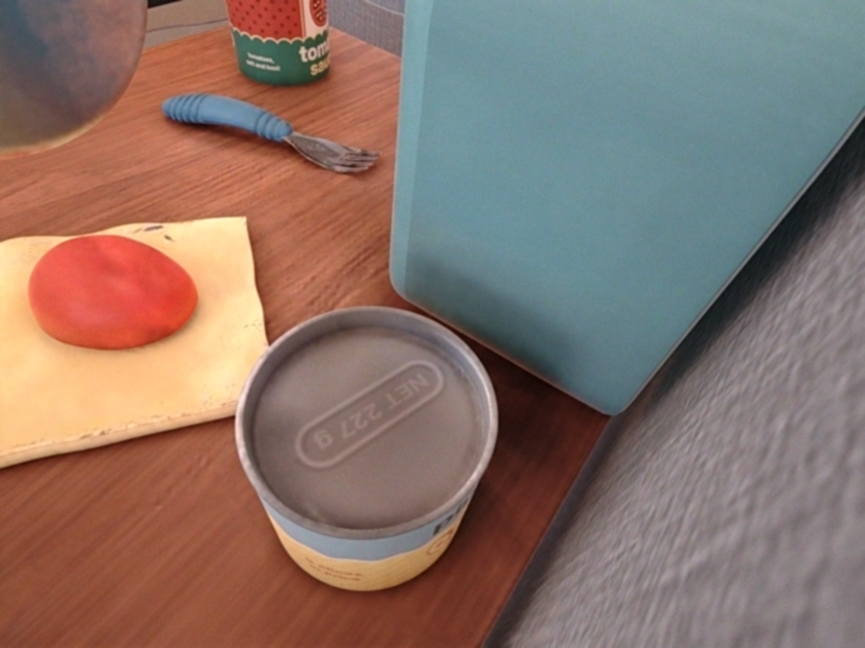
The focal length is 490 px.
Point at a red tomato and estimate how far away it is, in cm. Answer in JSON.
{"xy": [105, 290], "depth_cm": 17.2}
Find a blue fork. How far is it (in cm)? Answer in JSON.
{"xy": [240, 112], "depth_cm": 27.8}
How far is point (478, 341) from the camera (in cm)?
18.7
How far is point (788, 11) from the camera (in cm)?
8.6
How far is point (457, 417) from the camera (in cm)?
13.3
